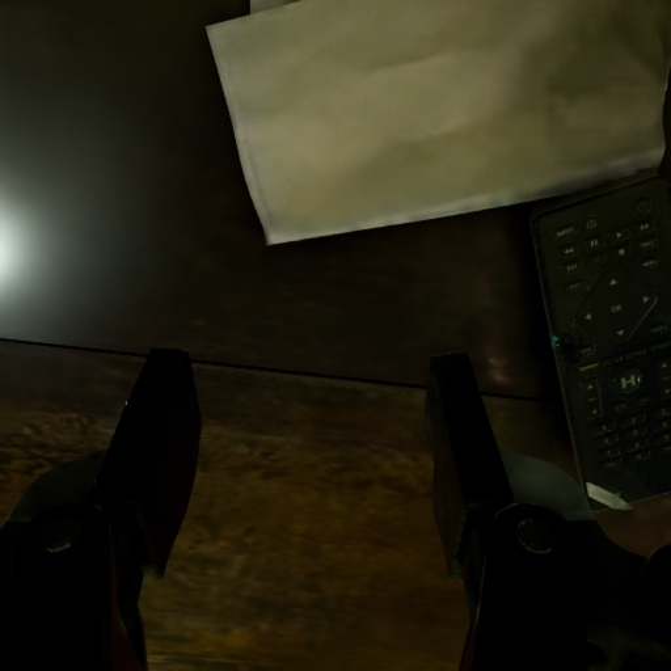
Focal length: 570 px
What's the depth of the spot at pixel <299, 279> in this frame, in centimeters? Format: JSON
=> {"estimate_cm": 26.1}
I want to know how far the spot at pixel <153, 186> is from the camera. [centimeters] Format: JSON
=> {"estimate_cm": 24.1}
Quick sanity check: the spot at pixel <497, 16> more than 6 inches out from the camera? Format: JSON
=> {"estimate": true}
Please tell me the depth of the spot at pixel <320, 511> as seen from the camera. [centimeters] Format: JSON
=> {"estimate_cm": 32.9}
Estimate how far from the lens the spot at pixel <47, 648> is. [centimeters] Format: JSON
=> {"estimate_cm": 6.2}
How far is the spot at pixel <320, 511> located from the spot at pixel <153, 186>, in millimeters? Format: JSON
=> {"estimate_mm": 199}
